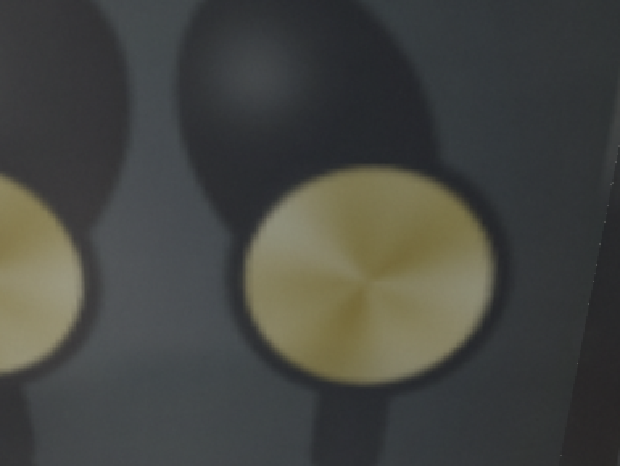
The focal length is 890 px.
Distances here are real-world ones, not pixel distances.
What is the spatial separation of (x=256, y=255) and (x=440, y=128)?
0.018 metres

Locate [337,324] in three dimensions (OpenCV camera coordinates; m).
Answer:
(0.002, 0.008, 0.076)

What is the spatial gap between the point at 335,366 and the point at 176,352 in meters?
0.014

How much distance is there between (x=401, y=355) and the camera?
0.078 metres

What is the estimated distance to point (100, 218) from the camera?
72 mm

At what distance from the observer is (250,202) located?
71 millimetres

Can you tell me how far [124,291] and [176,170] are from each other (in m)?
0.012

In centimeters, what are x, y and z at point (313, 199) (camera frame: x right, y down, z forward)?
(0.0, -0.3, 7.1)

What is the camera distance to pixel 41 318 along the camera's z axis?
0.248 feet

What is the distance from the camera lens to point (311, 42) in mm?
66

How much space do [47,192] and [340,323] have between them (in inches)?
1.05

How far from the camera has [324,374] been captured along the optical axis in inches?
3.09

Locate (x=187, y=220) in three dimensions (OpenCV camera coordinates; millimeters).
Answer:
(-10, -1, 72)

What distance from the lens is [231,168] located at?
7.0cm

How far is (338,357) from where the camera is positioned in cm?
7.8

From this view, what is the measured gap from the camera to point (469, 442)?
0.082m

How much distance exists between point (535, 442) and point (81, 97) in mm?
50

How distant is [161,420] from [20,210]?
2.3 cm
